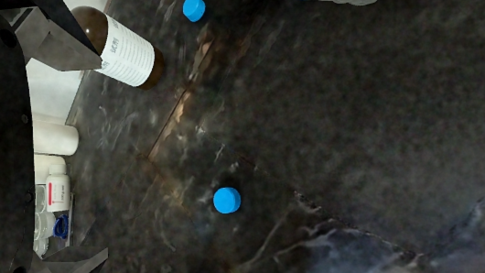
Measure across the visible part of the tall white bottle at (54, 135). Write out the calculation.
Real span ~ 6.4 cm
Edges: (53, 153), (56, 123)
Apparent span = sqrt((56 - 53)**2 + (153 - 123)**2) = 30 px
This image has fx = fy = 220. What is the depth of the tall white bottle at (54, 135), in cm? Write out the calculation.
Depth = focal length * real span / apparent span = 220 * 6.4 / 30 = 46.9 cm
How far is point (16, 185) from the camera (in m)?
0.06
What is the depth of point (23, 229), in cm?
6.6
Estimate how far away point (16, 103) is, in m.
0.06
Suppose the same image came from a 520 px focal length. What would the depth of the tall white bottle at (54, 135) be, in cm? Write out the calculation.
Depth = focal length * real span / apparent span = 520 * 6.4 / 30 = 110.9 cm
